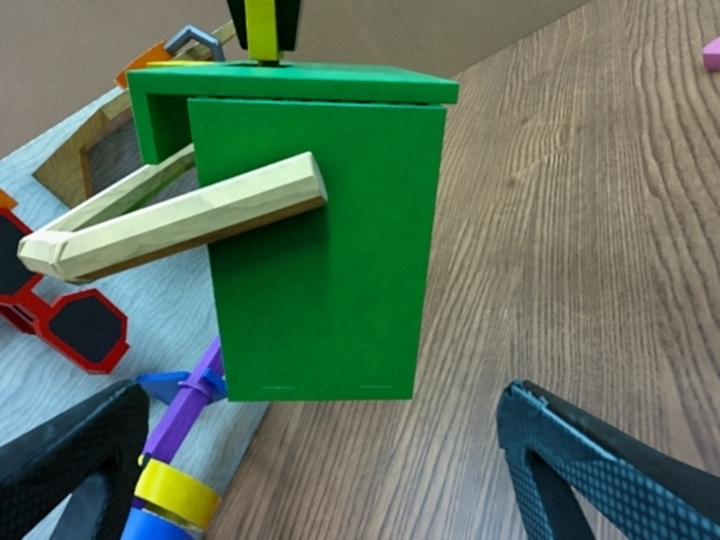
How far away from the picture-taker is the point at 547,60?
0.633 m

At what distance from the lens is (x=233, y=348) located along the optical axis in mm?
99

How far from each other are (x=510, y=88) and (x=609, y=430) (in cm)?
66.4

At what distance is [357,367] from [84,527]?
0.192 ft

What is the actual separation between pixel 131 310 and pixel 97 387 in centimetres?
6.0

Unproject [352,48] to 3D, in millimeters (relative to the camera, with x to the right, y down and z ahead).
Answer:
(-15, -431, 835)

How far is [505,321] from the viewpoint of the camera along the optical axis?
326 millimetres

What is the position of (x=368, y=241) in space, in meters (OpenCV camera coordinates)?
(0.002, -0.006, 0.088)

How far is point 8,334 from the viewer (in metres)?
0.270

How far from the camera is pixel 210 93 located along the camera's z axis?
7.5 cm

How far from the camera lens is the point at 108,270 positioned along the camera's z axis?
0.079 meters

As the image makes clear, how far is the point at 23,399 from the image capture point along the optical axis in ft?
0.886

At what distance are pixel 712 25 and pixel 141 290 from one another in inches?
24.55

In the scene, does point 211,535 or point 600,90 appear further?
point 600,90

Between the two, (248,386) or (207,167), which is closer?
(207,167)

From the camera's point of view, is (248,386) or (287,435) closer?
(248,386)

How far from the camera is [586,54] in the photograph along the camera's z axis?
57.4cm

